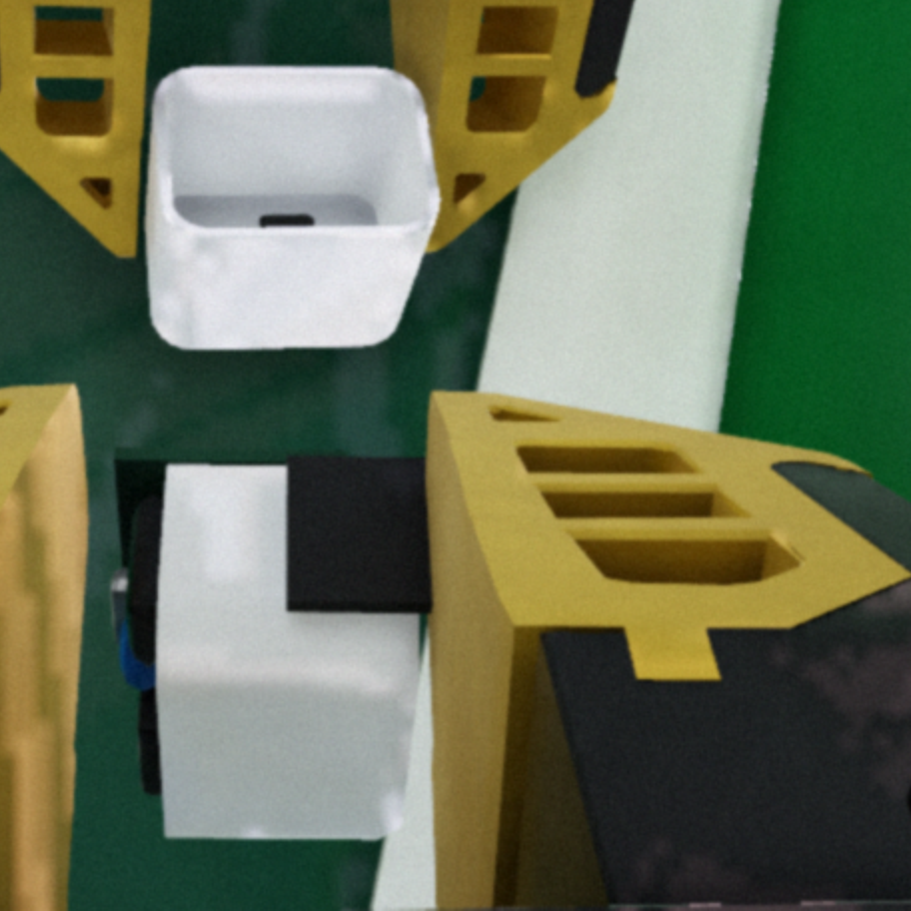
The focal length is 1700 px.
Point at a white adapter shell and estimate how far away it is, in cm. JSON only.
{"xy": [252, 198], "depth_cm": 26.8}
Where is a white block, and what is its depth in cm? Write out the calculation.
Pixel: (282, 716)
Opposite edges: (268, 838), (273, 449)
Size in the image = √((273 − 268)² + (838 − 449)²) = 389 px
True size ≈ 3.4 cm
Depth = focal length × true size / size in the image = 1700 × 3.4 / 389 = 14.9 cm
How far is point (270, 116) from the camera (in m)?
0.25
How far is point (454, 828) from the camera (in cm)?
10.3
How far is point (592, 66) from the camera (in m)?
0.24
